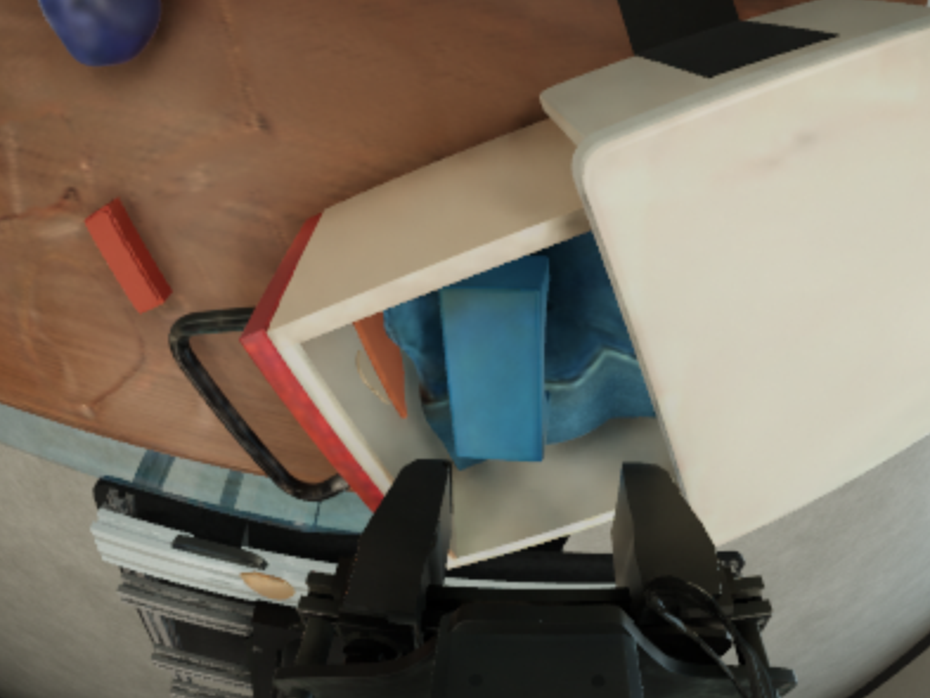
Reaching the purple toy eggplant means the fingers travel 13.5cm to the left, 13.4cm up and 3.8cm forward.
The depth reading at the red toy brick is 18.5cm.
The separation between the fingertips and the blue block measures 2.9cm.
